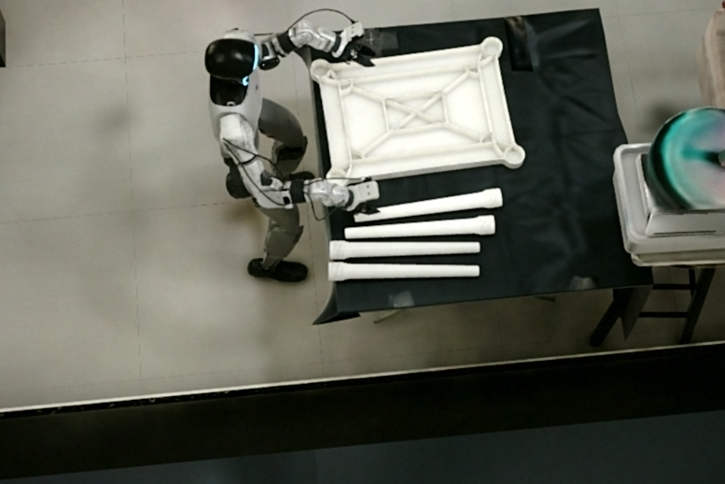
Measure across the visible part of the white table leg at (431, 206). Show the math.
True size ≈ 42.8 cm
Edge pixels: (354, 218), (501, 197)
Size in the image = √((501 − 354)² + (218 − 197)²) = 148 px
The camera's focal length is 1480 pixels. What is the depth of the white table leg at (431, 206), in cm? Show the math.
Depth = focal length × true size / size in the image = 1480 × 42.8 / 148 = 428.0 cm
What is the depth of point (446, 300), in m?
4.23
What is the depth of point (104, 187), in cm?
519.7
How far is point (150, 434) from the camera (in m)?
4.85
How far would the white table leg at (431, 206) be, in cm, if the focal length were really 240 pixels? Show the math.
Depth = focal length × true size / size in the image = 240 × 42.8 / 148 = 69.4 cm
